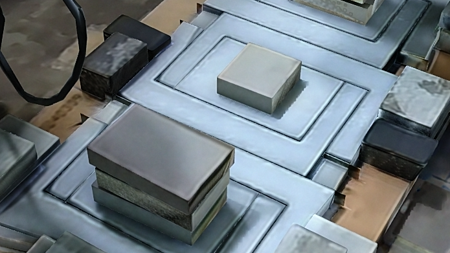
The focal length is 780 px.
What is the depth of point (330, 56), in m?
0.664
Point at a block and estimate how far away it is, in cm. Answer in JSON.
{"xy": [135, 212], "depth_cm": 53.5}
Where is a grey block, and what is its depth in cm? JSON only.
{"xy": [136, 144], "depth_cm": 52.1}
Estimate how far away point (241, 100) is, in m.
0.622
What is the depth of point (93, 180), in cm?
56.9
